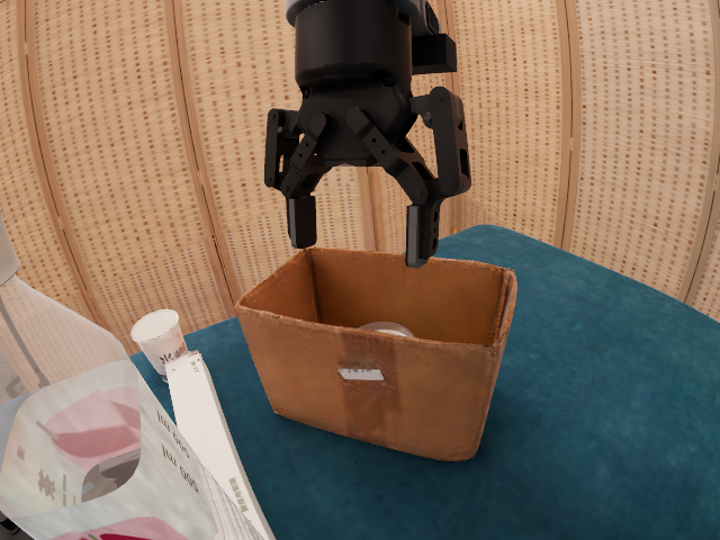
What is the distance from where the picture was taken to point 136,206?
885mm

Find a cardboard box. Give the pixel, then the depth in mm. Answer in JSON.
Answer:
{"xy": [380, 389], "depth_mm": 273}

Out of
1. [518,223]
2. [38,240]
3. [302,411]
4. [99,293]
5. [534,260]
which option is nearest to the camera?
[302,411]

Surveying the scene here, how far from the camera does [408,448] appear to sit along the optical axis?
30.1 cm

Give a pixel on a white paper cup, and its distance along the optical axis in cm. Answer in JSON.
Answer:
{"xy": [154, 343], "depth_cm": 37.7}

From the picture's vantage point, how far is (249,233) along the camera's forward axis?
41.42 inches

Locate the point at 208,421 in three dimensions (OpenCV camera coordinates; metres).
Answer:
(-0.155, 0.155, 0.307)

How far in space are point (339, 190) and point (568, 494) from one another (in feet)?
3.320

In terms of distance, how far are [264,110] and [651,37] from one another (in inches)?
44.56

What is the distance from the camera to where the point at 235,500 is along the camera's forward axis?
8.99 inches

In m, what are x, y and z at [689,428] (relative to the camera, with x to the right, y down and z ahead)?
(0.374, 0.180, 0.234)

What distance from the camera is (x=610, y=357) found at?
0.365m

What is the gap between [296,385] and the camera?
1.043 ft

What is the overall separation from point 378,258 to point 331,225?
2.566 feet

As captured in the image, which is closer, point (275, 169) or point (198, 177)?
point (275, 169)

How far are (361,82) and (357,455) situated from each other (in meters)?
0.321

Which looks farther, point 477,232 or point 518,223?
point 518,223

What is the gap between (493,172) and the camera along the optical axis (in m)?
1.219

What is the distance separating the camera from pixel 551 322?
45.1 cm
